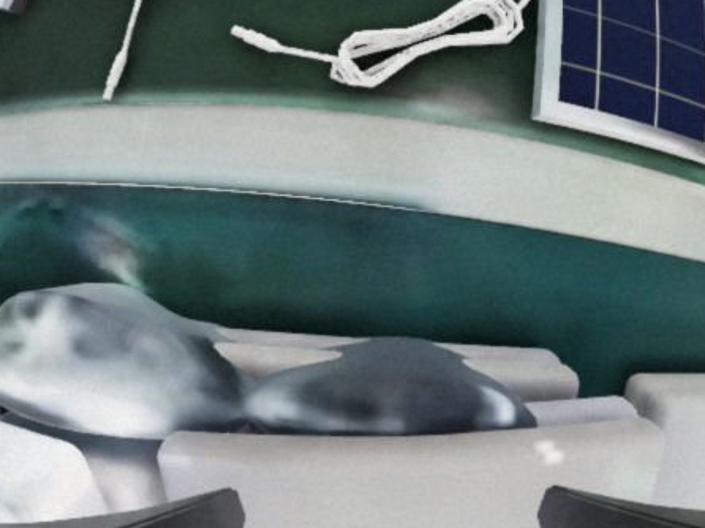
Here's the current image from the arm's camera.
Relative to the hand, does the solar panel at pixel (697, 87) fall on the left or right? Right.
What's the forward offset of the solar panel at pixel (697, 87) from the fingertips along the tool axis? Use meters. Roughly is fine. Around 0.16 meters.
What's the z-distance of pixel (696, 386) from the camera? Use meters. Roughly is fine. Around 0.21 meters.
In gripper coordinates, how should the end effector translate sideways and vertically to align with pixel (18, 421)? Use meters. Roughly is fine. Left 0.18 meters, down 0.04 meters.
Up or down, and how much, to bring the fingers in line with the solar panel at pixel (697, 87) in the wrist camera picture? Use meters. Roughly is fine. Up 0.10 meters.
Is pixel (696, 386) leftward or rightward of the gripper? Right.
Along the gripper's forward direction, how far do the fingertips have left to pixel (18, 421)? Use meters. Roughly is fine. Around 0.06 meters.
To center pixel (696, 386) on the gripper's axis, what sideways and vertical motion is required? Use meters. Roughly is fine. Right 0.17 meters, down 0.05 meters.
